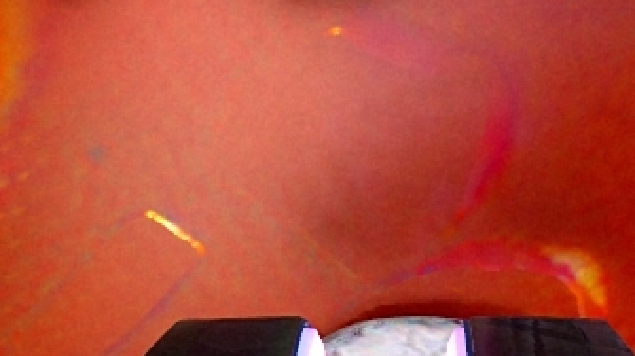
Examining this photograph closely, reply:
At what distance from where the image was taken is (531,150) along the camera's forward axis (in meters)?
0.172

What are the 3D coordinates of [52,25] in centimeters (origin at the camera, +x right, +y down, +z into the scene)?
(-7.2, -4.2, 18.3)

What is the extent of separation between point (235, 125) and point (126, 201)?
0.042m

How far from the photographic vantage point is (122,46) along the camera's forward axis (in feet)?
0.597

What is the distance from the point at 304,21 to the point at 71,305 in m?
0.117

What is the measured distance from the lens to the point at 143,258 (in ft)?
0.653

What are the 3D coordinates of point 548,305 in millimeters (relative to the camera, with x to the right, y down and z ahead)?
(74, 41, 184)

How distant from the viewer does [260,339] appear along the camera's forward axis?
0.113 meters

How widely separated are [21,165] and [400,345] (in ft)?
0.408

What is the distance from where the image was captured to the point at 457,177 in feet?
0.583

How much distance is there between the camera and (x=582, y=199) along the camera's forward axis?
0.571ft

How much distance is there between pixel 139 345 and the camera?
0.681ft

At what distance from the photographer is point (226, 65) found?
0.587ft

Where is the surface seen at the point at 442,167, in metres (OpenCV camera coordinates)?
(0.038, -0.003, 0.178)

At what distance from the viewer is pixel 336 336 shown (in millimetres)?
189
